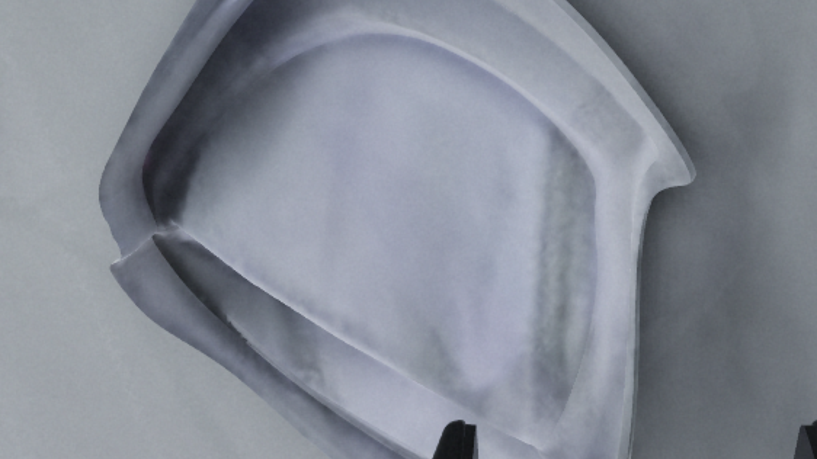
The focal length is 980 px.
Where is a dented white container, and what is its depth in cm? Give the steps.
Position in the image: (330, 143)
Edges: (165, 51), (639, 346)
Size in the image = √((639 − 165)² + (346 − 51)²) = 558 px
Real size ≈ 6.2 cm
Depth = focal length × real size / size in the image = 980 × 6.2 / 558 = 10.9 cm
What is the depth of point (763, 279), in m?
0.12
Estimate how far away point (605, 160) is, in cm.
11.1
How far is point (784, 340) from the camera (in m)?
0.12
